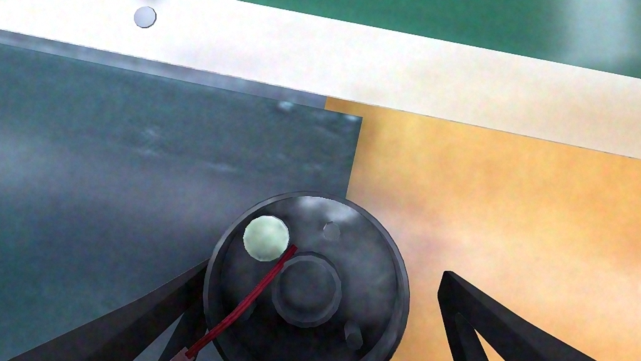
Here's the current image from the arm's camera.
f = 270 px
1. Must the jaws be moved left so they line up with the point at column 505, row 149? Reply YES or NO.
NO
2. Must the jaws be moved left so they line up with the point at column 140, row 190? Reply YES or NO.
YES
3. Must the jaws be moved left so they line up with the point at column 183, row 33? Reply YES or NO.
YES
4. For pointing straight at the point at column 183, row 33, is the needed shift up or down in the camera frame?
up
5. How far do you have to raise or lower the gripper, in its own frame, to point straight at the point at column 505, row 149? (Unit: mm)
up by 30
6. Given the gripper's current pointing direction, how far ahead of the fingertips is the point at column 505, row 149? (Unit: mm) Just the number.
76
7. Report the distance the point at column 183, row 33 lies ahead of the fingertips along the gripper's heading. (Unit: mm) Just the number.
107
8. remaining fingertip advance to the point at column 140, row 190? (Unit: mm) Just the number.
56
